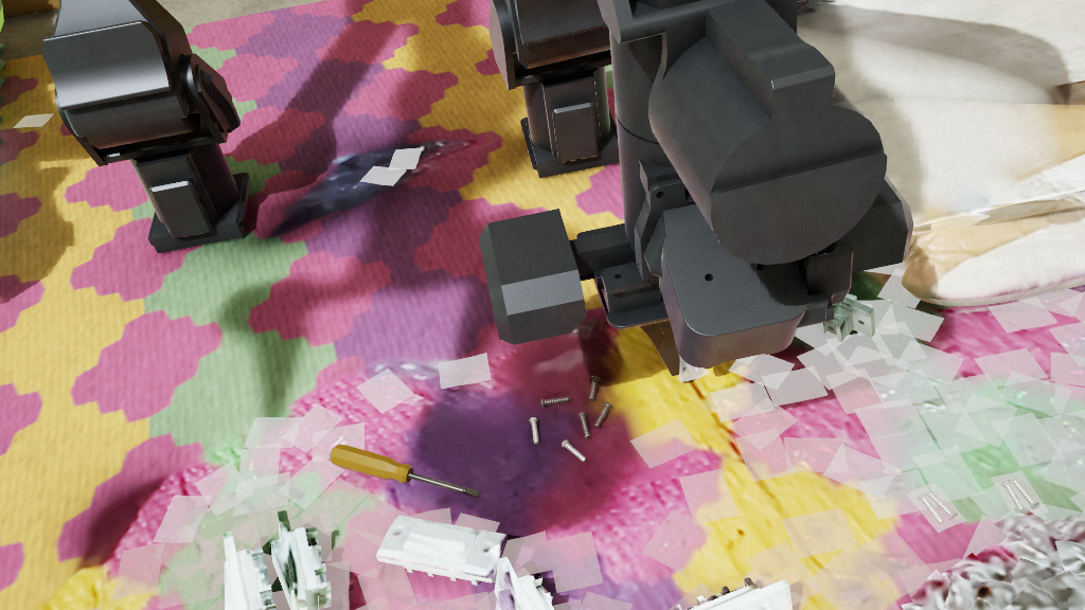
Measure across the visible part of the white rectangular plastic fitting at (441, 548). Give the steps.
True size ≈ 2.4 cm
Edge pixels: (436, 575), (446, 524)
Size in the image = √((446 − 436)² + (575 − 524)²) = 52 px
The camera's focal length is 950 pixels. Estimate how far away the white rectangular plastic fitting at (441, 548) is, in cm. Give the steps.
Depth = focal length × true size ÷ size in the image = 950 × 2.4 ÷ 52 = 43.8 cm
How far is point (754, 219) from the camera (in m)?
0.294
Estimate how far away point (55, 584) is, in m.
0.462
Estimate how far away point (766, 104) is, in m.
0.273
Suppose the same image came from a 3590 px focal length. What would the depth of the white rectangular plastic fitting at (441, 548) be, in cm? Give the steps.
Depth = focal length × true size ÷ size in the image = 3590 × 2.4 ÷ 52 = 165.7 cm
